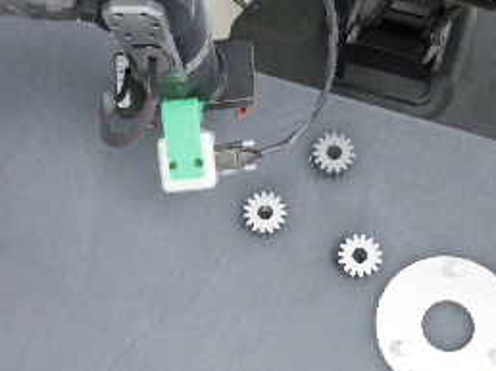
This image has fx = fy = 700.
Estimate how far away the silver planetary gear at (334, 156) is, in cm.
68.4
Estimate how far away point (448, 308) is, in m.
0.694
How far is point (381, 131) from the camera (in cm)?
72.4
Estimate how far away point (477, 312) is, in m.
0.684
